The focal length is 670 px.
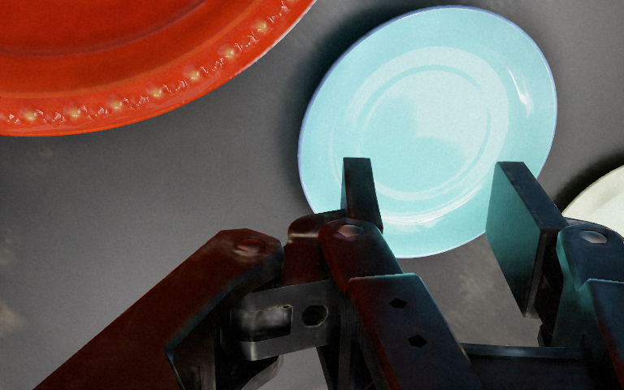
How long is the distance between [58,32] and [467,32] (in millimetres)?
133

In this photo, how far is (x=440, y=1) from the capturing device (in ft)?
0.768

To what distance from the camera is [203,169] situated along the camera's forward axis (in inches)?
9.56

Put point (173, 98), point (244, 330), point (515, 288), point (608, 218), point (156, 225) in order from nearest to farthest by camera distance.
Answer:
point (244, 330) → point (515, 288) → point (173, 98) → point (156, 225) → point (608, 218)

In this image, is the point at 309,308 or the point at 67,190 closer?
the point at 309,308

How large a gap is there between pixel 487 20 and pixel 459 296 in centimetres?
12.6

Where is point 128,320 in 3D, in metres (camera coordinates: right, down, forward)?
(-0.027, 0.018, 0.099)

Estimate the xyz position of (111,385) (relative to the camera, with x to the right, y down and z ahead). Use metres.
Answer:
(-0.026, 0.024, 0.086)

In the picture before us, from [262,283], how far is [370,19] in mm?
141

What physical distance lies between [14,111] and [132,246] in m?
0.092

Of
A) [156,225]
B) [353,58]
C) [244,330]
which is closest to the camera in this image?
[244,330]

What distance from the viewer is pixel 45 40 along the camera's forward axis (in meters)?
0.182

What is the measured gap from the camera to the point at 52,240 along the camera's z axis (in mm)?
242

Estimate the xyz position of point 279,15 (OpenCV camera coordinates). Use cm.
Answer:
(-0.8, -4.5, 17.0)

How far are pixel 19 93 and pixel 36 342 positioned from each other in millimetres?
129

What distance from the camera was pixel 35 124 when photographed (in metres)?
0.171

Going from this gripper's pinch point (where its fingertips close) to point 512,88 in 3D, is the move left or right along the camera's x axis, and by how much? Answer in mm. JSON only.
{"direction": "right", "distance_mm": 45}

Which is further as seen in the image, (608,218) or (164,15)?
(608,218)

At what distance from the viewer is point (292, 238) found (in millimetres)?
134

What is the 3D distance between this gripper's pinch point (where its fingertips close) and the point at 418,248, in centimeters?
10.0

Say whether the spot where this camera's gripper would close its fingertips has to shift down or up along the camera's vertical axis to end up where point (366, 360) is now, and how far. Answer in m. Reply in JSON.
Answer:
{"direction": "down", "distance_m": 0.023}

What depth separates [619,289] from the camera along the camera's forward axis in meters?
0.102

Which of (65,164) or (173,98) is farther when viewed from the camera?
(65,164)

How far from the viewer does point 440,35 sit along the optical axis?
0.233 metres

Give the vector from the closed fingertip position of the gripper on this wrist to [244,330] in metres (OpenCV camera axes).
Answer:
(-0.042, 0.025, -0.049)

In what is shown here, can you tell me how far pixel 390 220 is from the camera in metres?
0.266

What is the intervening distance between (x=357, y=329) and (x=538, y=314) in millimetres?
57
